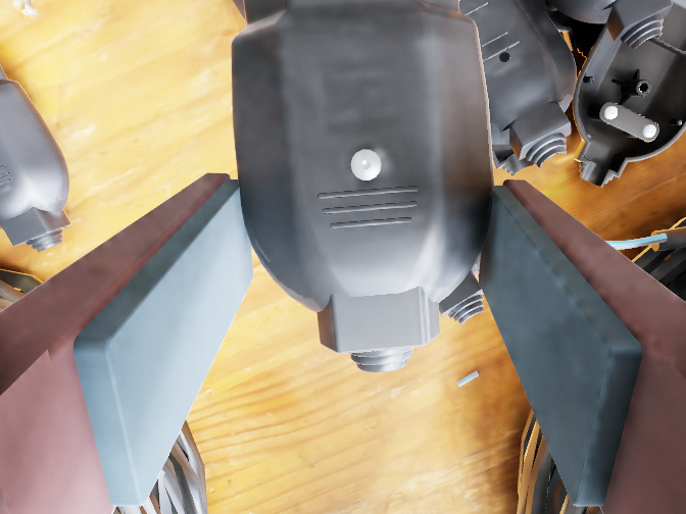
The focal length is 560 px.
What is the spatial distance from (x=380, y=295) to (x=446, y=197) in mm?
19

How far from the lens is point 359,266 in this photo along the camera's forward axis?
0.092 meters

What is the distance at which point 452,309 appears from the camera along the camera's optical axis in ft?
0.622

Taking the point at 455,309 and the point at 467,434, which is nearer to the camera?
the point at 455,309

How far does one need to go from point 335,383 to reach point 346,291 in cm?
17.5

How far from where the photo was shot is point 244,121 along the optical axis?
3.80 inches

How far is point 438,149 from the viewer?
8.9cm

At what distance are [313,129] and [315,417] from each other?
0.658 ft

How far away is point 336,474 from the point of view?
0.272m

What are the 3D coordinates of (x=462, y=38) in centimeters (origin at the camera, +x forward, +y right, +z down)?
(9.3, 2.0, -3.5)

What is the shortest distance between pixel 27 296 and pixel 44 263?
218 mm

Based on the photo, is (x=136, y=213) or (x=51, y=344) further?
(x=136, y=213)

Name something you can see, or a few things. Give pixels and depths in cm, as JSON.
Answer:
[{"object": "black plug", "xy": [400, 227], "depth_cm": 9.0}]

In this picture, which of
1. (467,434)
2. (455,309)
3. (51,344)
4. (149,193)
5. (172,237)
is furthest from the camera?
(467,434)

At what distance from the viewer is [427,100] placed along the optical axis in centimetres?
8.8

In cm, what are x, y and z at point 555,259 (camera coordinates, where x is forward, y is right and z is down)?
(6.7, 2.6, 0.0)

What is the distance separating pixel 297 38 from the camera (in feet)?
0.293

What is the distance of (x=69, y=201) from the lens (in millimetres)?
246
